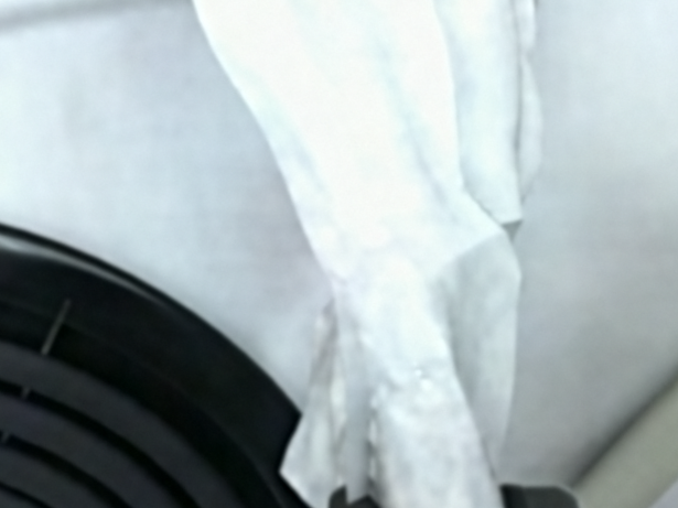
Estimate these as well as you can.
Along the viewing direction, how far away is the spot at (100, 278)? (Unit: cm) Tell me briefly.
About 23.2 centimetres.
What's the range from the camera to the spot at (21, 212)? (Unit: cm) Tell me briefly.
Looks like 22.9 centimetres.
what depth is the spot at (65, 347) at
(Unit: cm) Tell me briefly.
25.0 centimetres, roughly.
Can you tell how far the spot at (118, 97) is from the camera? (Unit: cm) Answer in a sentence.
Its depth is about 22.2 centimetres.
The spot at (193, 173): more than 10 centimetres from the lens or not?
Yes
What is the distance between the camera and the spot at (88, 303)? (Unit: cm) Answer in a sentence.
That's 23.2 centimetres.
